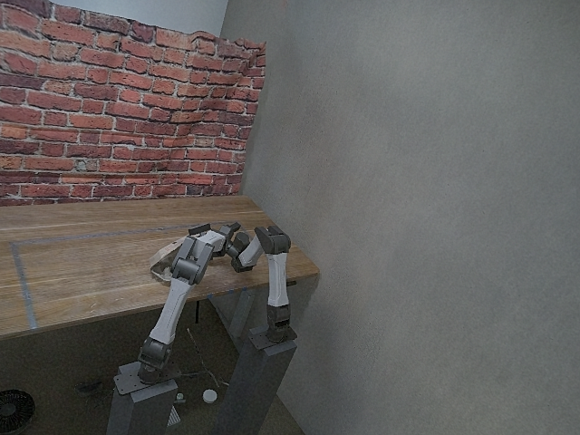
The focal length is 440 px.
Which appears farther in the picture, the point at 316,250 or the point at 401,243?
the point at 316,250

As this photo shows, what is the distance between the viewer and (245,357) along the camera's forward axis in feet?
5.669

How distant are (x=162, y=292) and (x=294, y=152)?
1.019 metres

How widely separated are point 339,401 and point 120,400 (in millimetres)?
1164

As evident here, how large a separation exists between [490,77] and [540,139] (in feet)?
0.919

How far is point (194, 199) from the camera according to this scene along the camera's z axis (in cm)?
240.6

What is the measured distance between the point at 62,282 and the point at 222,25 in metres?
1.884

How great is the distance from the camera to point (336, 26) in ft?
6.699

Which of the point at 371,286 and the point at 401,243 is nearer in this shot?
the point at 401,243

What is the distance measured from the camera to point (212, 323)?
2871 mm

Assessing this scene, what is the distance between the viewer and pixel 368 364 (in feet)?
6.644

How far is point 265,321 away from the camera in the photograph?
258.3 centimetres

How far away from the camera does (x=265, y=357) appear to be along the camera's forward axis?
63.75 inches

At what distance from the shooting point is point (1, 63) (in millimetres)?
1578

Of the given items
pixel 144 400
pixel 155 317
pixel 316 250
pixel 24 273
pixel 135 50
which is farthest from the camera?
pixel 155 317

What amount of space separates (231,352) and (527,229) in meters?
1.868

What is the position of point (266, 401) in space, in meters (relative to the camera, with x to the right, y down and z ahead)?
(-0.096, 0.761, 1.812)

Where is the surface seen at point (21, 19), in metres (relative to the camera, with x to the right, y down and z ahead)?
(-0.957, -0.705, 1.547)

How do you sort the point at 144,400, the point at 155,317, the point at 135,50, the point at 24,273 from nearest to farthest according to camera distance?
the point at 144,400 → the point at 24,273 → the point at 135,50 → the point at 155,317

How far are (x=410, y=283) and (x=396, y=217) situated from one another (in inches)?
11.11

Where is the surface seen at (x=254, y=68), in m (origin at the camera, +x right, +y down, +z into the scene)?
(-0.183, -0.761, 2.231)

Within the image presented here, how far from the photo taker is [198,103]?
2.133 metres

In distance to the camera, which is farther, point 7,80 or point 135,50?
point 135,50
